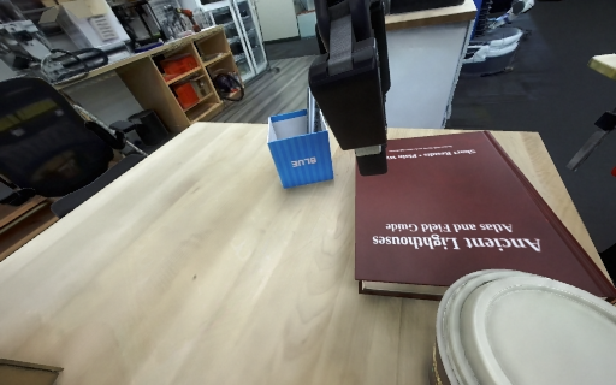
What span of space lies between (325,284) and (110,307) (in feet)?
0.92

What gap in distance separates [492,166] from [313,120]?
0.839ft

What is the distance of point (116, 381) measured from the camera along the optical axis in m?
0.22

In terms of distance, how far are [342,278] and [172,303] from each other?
8.26 inches

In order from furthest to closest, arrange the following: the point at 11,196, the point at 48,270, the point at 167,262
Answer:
the point at 11,196 > the point at 48,270 > the point at 167,262

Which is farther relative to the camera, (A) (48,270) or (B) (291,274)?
(A) (48,270)

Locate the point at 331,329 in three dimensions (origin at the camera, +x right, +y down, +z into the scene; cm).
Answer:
(2.3, 13.6, 21.7)

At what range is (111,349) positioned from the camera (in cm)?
24.3

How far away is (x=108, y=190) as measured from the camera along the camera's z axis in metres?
0.49

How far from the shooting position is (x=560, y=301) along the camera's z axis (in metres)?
0.10

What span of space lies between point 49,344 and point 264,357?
0.887 feet

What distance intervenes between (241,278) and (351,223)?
0.16 metres

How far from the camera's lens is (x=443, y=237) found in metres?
0.22

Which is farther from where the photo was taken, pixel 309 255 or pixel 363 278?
pixel 309 255

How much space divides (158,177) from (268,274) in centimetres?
38.5

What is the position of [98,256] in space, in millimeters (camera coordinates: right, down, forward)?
(-335, 103, 348)

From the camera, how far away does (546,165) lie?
0.31 metres

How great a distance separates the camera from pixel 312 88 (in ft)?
0.29

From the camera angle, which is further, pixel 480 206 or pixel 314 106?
pixel 314 106

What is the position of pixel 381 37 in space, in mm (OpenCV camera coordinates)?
(37, -78, 110)

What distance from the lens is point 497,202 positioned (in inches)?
9.35

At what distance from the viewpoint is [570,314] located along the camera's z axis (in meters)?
0.10

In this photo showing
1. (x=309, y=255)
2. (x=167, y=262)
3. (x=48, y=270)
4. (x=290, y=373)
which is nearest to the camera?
(x=290, y=373)
